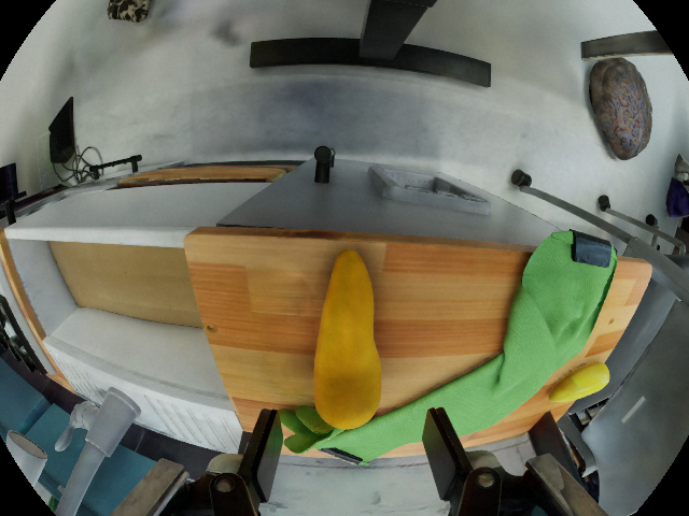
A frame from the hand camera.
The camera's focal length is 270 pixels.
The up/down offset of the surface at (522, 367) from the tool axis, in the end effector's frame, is 0.8 inches down.
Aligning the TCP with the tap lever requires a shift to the left.
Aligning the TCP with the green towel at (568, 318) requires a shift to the right.
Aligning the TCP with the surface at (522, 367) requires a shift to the right.
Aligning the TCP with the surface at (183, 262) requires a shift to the left.
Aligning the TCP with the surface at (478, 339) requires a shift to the right.
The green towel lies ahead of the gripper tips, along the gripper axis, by 1.5 inches.
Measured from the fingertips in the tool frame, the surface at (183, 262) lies 6.3 inches left, 1.8 inches up and 5.2 inches forward.
